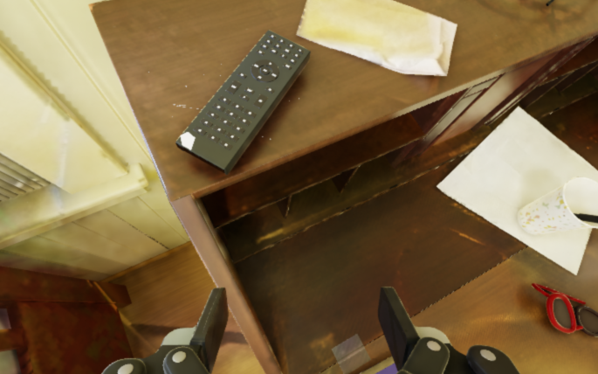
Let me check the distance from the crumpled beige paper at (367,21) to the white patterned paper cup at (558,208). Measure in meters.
roughly 0.435 m
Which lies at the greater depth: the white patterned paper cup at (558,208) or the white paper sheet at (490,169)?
The white paper sheet sits farther back.
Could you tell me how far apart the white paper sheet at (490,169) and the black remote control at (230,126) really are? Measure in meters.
I'd say 0.572 m.
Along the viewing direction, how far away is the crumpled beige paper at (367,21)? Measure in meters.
It's roughly 0.361 m from the lens.
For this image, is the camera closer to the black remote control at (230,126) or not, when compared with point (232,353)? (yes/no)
yes
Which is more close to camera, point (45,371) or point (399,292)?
point (399,292)
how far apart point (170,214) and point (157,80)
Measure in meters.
It's about 0.733 m.
